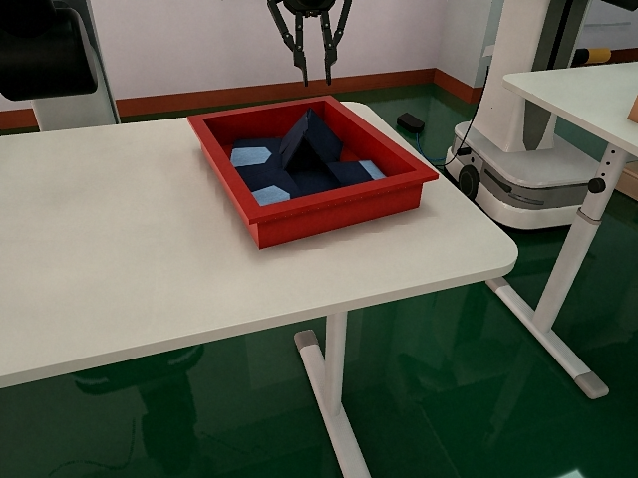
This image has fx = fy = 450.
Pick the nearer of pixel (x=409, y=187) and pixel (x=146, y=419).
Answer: pixel (x=409, y=187)
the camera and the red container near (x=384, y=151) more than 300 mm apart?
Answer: yes
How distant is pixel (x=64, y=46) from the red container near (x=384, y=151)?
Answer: 770 mm
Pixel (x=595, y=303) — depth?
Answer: 1562 mm
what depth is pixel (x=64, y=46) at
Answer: 991 mm
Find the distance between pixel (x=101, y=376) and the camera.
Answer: 1296 mm
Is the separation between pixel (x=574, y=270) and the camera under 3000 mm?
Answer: yes
